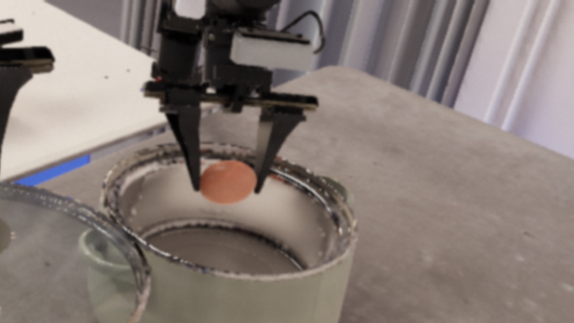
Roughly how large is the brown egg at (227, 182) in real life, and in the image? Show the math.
Real size ~ 5.4 cm
Edges: (199, 182), (256, 182)
Size in the image = 256 - 199 = 57 px
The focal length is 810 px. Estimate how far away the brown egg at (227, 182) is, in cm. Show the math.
Distance from the camera = focal length * real size / size in the image = 810 * 5.4 / 57 = 76.7 cm
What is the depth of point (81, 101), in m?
1.166
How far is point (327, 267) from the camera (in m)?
0.690
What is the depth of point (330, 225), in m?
0.785
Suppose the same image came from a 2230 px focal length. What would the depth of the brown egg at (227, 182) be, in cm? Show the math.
Distance from the camera = focal length * real size / size in the image = 2230 * 5.4 / 57 = 211.3 cm
